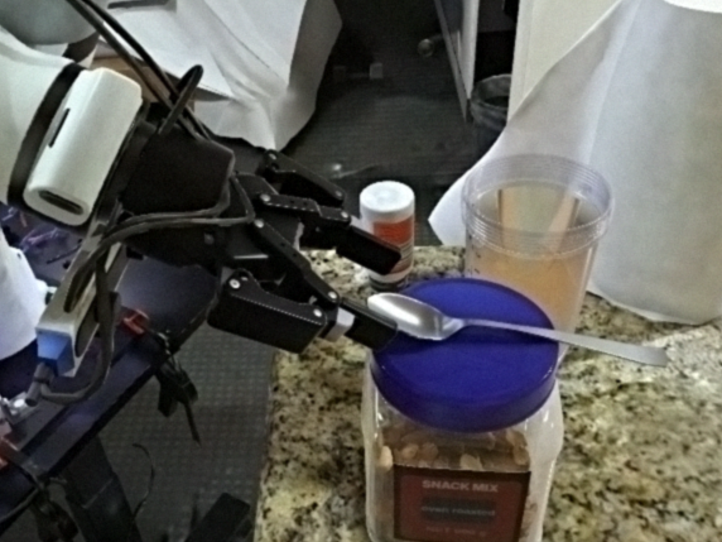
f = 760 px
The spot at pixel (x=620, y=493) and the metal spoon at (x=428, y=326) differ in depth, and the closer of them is the metal spoon at (x=428, y=326).
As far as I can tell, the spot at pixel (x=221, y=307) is 38.5cm from the camera.
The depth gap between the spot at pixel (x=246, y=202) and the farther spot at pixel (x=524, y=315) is 7.8cm.
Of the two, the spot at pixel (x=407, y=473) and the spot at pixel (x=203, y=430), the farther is the spot at pixel (x=203, y=430).
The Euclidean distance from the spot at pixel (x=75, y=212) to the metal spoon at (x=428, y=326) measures 22.7cm.
